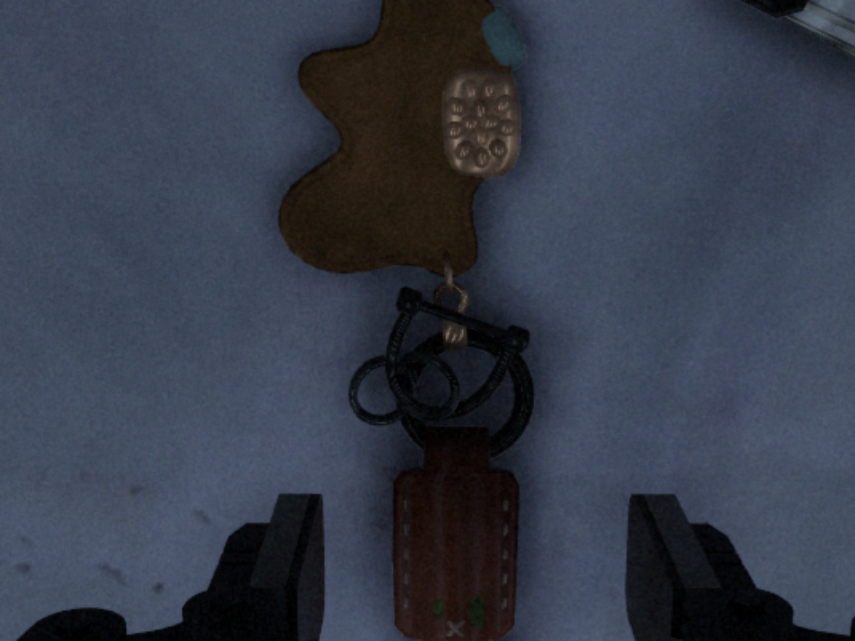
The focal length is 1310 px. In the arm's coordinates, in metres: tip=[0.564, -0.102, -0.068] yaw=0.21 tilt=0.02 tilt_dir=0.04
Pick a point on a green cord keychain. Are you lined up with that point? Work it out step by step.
Green cord keychain: pixel (435, 61)
Going straight down, the gripper lands at: (471, 511)
Error right in the picture ≈ -0.007 m
Error up in the picture ≈ 0.077 m
Picture right, in the arm's axes = (cos(yaw), sin(yaw)) = (cos(0.21), sin(0.21)) = (0.978, 0.208)
Picture up, in the arm's axes = (-sin(yaw), cos(yaw)) = (-0.208, 0.978)
Move = error right · picture right + error up · picture up = -0.007 · (0.978, 0.208) + 0.077 · (-0.208, 0.978) = (-0.023, 0.074) m
Target = tip + move = (0.564, -0.102) + (-0.023, 0.074) = (0.541, -0.028) m
Distance to move = √((-0.023)² + 0.074²) = 0.077 m
Lined up (within 0.02 m)? 0.077 ≥ 0.02, so no
